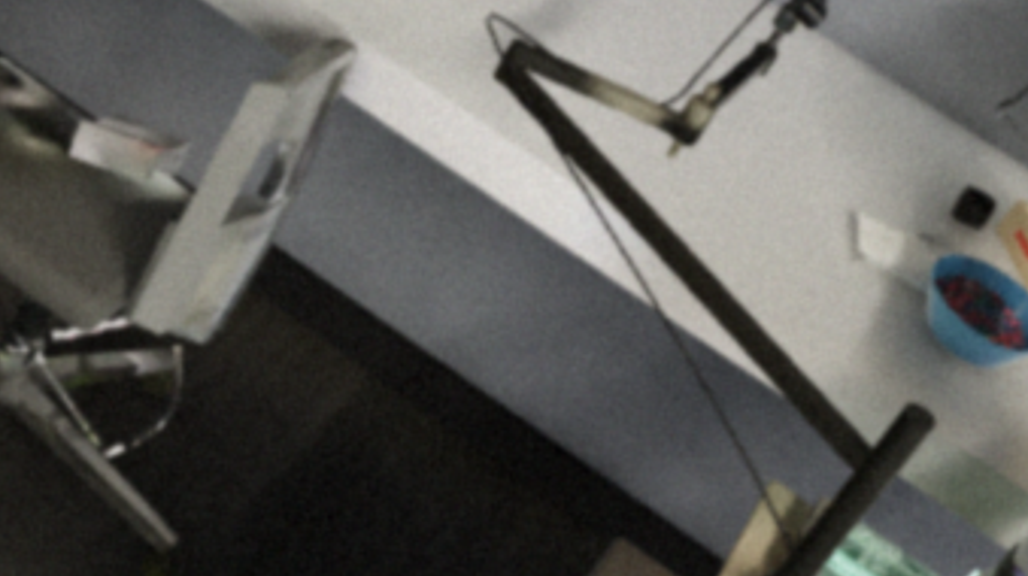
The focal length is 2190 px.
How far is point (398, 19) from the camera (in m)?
2.95
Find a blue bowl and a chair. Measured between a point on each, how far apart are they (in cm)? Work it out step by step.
Blue bowl: at (1023, 301), depth ≈ 293.2 cm
Chair: at (74, 225), depth ≈ 290.8 cm
Difference in the image plane ≈ 127.0 cm
Depth difference = 293.2 − 290.8 = 2.4 cm
Distance = √(difference in the image plane² + depth difference²) = √(127.0² + 2.4²) = 127.0 cm
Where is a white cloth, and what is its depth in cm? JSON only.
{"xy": [920, 259], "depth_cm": 300.7}
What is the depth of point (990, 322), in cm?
289.0
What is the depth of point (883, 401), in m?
2.74
